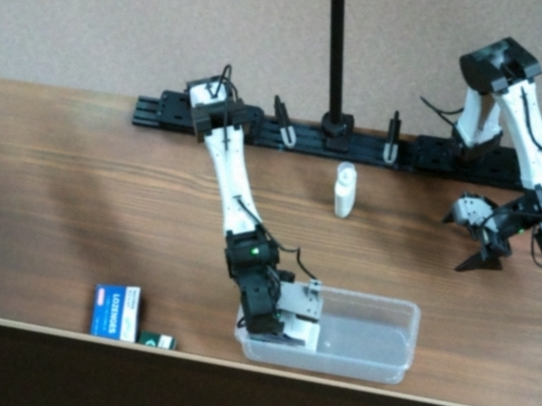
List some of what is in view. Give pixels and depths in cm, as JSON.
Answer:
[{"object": "white bottle", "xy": [341, 205], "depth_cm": 307.7}, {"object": "clear plastic container", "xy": [385, 339], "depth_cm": 300.5}]

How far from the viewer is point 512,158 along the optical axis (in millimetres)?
3128

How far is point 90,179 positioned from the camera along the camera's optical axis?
317.6 centimetres

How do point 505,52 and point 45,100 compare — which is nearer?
point 505,52

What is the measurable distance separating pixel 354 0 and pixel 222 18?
1.129ft

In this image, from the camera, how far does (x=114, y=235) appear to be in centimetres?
311.7

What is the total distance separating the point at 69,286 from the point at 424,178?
70.5 centimetres

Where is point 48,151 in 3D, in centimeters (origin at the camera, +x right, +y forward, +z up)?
(-43.2, 320.6, 9.9)

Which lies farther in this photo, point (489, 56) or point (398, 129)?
point (398, 129)

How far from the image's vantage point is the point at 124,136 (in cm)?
321.8

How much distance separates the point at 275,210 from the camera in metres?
3.136

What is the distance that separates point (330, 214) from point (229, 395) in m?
0.879

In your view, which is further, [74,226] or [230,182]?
[74,226]

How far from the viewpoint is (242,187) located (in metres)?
2.729

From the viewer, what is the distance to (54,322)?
119.54 inches

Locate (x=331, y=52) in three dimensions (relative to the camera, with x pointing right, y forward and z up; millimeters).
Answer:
(109, 2976, 272)

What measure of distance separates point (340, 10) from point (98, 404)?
0.848 meters

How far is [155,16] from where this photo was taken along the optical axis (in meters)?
4.239
